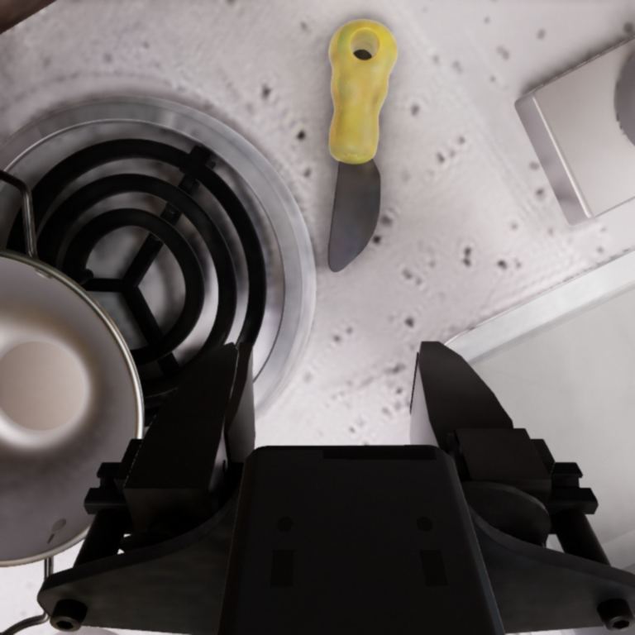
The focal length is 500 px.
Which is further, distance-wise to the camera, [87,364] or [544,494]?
[87,364]

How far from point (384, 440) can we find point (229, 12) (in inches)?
6.65

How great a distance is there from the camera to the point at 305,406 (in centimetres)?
19.5

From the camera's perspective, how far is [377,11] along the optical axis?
0.587ft

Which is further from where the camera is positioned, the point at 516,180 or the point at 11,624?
the point at 11,624

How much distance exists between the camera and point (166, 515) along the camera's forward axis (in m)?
0.092

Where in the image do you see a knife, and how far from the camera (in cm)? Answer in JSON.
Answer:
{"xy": [352, 136], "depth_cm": 16.8}

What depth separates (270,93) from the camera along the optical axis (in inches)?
7.20

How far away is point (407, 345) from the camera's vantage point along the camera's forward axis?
7.56 inches

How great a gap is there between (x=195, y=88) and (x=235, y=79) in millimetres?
15

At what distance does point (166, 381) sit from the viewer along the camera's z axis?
17.7cm

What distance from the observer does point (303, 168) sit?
0.608 ft

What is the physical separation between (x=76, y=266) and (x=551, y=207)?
172 millimetres

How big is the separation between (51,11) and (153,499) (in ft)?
0.600

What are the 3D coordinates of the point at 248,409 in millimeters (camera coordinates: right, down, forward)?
(-17, 22, 122)

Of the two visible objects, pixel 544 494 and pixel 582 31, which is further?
pixel 582 31

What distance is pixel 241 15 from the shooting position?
18.0 centimetres

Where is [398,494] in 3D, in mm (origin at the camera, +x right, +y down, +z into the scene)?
(10, 22, 61)
